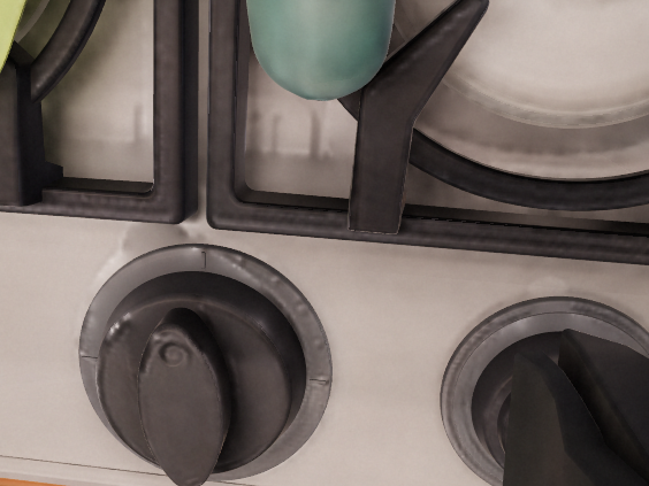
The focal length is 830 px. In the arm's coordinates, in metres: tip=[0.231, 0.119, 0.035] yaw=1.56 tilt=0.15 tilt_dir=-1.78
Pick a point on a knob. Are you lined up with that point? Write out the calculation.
Knob: pixel (183, 363)
Going straight down, the gripper lands at: (319, 219)
Offset right in the image ≈ -0.026 m
Offset up in the image ≈ -0.028 m
Image right, in the arm's axes = (cos(yaw), sin(yaw)) = (cos(1.56), sin(1.56)) = (0.011, 1.000)
Image up, in the arm's axes = (-sin(yaw), cos(yaw)) = (-1.000, 0.011)
Move = offset right × image right + offset up × image up = -0.026 × (0.011, 1.000) + (-0.028) × (-1.000, 0.011) = (0.028, -0.026) m
Target = tip + move = (0.231, 0.119) + (0.028, -0.026) = (0.259, 0.093) m
Length of the move = √(0.028² + (-0.026)²) = 0.038 m
Lined up (within 0.02 m)? 0.038 ≥ 0.02, so no
